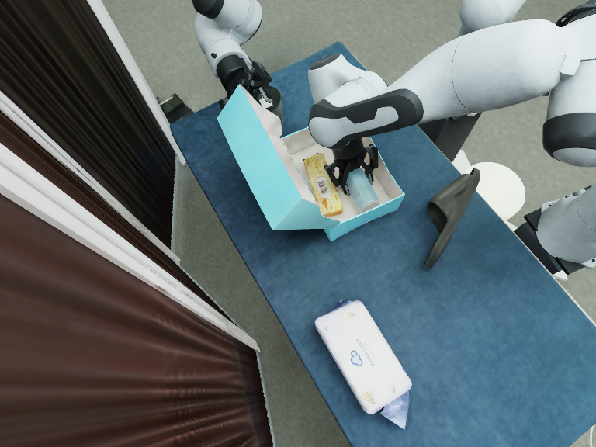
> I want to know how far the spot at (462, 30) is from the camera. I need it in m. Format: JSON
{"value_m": 0.947}
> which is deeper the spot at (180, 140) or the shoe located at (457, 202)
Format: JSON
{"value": "spot at (180, 140)"}
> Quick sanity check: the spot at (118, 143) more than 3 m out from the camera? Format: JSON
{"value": false}
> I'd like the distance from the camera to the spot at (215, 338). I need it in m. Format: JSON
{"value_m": 0.900}
